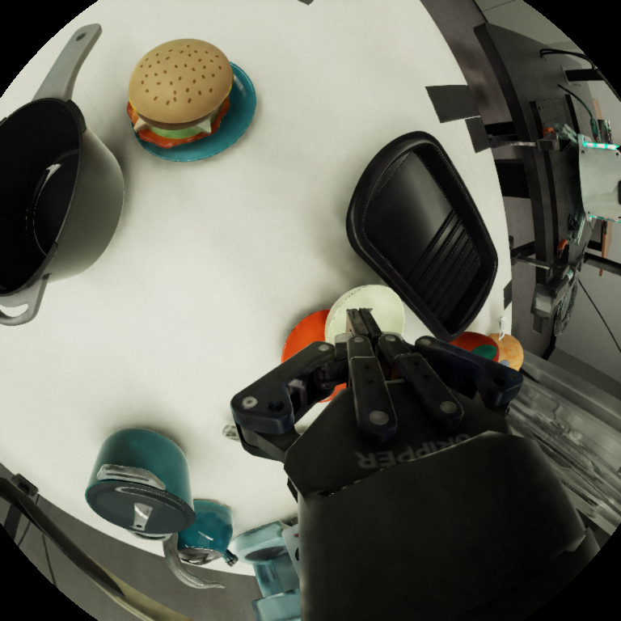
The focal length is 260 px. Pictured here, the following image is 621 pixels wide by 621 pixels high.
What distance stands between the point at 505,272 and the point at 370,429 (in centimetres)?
44.6

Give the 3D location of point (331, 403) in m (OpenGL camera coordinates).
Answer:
(0.008, -0.035, -0.093)

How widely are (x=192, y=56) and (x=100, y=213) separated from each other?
10.7 cm

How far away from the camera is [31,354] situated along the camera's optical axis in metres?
0.148

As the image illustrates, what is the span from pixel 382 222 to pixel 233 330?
17.6cm

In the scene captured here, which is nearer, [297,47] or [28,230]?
[28,230]

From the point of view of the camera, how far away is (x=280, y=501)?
344 mm

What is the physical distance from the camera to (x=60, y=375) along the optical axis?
0.168 meters

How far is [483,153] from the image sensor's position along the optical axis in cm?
26.3

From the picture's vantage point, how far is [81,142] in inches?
2.77

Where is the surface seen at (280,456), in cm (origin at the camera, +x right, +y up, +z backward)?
(-1.0, -5.1, -8.0)

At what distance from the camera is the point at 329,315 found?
8.28 inches

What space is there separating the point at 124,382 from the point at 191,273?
12.9cm

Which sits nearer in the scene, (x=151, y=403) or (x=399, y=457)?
(x=399, y=457)

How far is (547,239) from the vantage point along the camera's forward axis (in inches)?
11.77

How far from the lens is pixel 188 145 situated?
154 millimetres

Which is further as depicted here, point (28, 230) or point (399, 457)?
point (28, 230)
